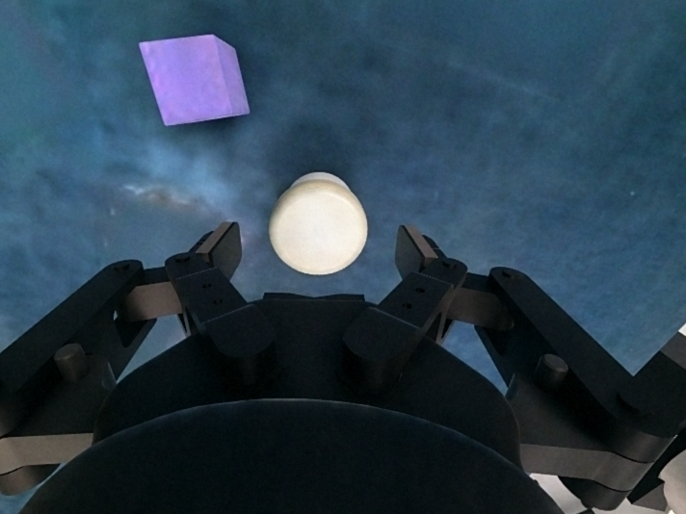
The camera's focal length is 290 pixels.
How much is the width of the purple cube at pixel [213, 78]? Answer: 4.7 cm
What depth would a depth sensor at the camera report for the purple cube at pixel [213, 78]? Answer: 14.3 cm
